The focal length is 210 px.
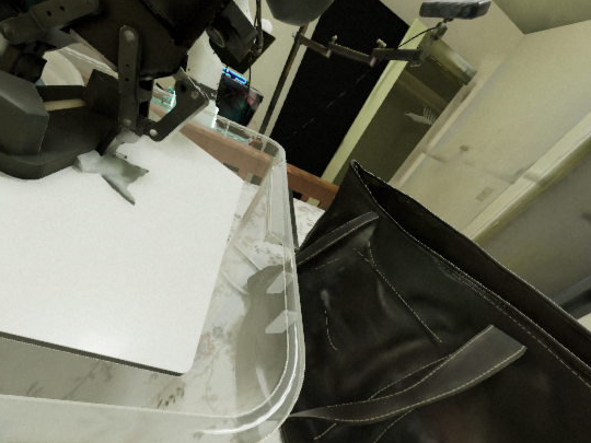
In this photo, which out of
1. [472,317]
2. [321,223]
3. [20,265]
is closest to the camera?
[20,265]

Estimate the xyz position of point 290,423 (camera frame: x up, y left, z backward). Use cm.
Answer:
(-26.3, 0.6, -26.8)

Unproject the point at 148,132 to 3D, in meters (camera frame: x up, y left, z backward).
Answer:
(0.075, 0.124, -0.172)

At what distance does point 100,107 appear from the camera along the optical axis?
7.55 inches

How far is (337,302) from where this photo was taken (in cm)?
31.9

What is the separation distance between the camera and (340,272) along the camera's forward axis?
1.126ft

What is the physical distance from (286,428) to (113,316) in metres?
0.279

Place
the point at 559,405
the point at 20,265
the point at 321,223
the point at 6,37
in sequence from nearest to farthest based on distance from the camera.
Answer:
the point at 20,265, the point at 6,37, the point at 559,405, the point at 321,223

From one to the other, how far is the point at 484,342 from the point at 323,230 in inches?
9.77

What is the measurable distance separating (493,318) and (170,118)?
1.286 feet

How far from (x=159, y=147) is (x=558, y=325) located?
0.488 metres

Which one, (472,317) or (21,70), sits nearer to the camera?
(21,70)

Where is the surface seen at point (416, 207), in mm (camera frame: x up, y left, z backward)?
(24, -211, -366)

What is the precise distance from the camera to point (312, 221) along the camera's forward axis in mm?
801

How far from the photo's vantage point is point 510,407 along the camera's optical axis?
0.643 feet

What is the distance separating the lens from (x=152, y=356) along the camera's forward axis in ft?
0.390

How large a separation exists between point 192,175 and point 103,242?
14.7 cm

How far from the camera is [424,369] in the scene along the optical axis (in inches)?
9.34

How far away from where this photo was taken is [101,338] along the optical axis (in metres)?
0.108

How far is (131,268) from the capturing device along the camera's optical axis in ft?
0.464

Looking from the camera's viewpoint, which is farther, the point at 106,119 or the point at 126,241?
the point at 106,119

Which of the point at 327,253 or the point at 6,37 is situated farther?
the point at 327,253

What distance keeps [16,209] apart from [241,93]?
3.385 ft
